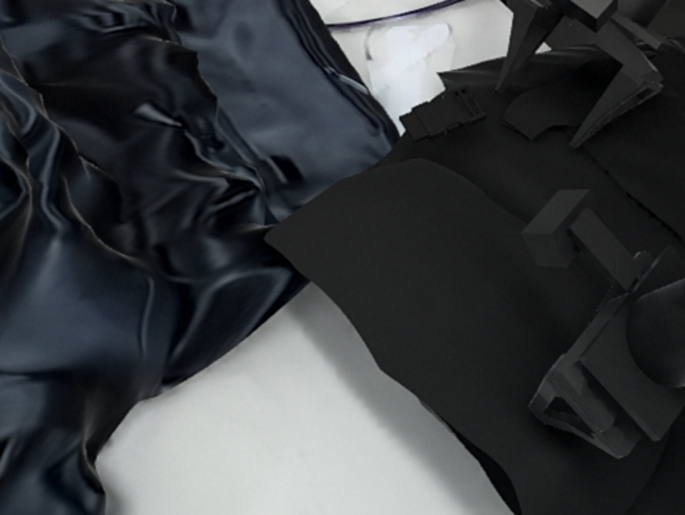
Need the camera-distance difference: the dark cord @ (x=364, y=24) minus pixel (x=572, y=293).
roughly 25.1cm

What is the depth value of pixel (x=19, y=55)?
roughly 93.7cm

Please report the distance between the lens and pixel (x=433, y=38).
roughly 107.8cm

How far from the camera would you say pixel (x=389, y=129) is?
roughly 98.3cm

Pixel (x=95, y=17): more than 160cm from the lens or not?
no

Find the real distance, not the image one, between pixel (x=95, y=17) and the dark cord @ (x=364, y=24).
roughly 25.3cm

How far away does pixel (x=173, y=246) sit from the point where this was shot?
roughly 87.3cm

